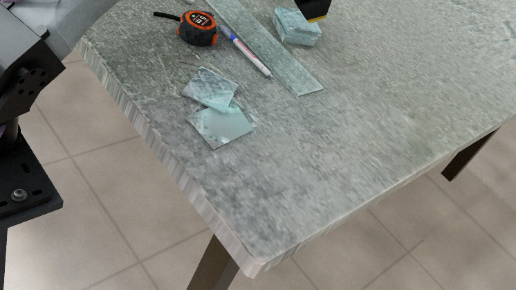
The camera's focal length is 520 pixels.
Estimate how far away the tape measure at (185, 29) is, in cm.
86.7
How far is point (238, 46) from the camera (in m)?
0.884
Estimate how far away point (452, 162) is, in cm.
208.4
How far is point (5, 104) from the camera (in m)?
0.494
